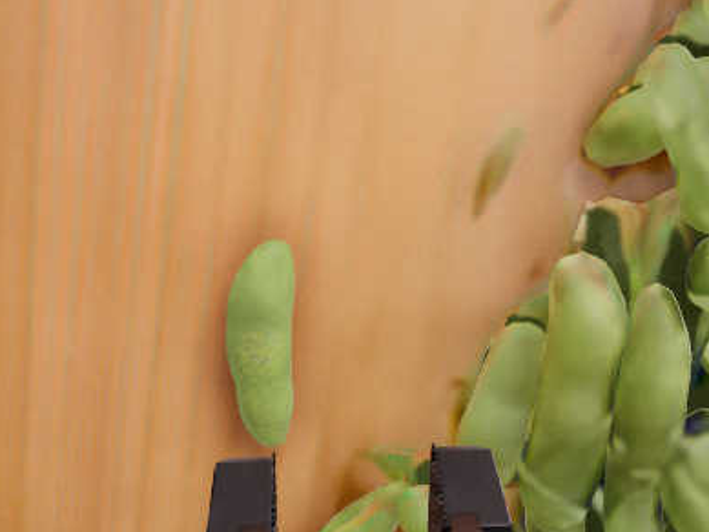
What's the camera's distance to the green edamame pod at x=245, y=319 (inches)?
8.1
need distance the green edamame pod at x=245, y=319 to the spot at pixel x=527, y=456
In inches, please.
2.2
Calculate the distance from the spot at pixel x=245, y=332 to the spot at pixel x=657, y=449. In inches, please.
2.8
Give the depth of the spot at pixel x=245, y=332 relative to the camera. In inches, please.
8.1
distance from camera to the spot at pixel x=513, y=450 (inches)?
8.6
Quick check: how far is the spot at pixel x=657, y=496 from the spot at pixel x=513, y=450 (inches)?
1.1
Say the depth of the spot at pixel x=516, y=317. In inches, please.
8.6
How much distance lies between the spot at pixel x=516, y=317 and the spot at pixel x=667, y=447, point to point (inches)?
1.4
